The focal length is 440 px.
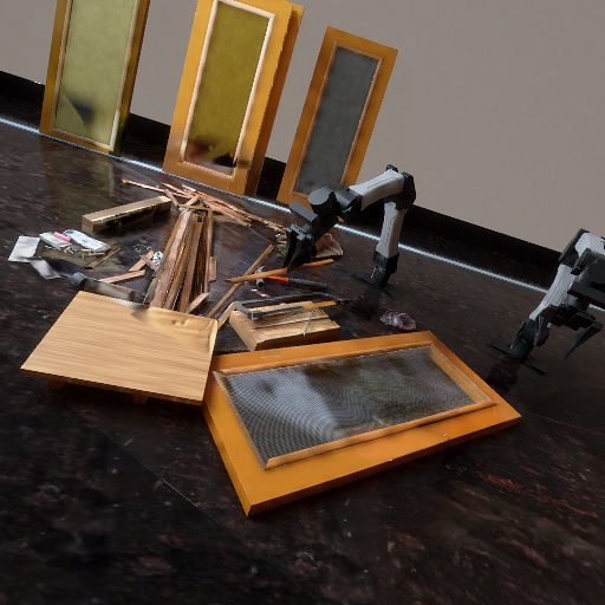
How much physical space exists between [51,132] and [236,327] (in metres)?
1.49

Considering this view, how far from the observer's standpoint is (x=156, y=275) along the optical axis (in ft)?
4.15

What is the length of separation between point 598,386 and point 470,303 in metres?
0.52

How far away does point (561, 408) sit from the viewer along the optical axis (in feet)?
4.34

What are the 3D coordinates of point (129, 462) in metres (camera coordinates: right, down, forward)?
(-0.302, 0.279, 0.775)

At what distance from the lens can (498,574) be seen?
2.616 ft

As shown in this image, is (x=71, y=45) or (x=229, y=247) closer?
(x=229, y=247)

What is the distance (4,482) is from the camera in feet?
2.25

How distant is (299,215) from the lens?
1.18m

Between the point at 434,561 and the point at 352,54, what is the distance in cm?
199.6

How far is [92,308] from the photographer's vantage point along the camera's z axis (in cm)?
99.9

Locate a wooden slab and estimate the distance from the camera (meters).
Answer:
[97, 351], 0.894 meters

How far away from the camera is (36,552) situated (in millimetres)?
620

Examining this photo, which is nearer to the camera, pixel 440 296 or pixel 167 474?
pixel 167 474

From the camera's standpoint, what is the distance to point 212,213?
175.6cm

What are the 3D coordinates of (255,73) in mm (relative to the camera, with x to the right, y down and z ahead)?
(-199, -975, 1893)

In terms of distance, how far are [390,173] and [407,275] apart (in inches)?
22.88
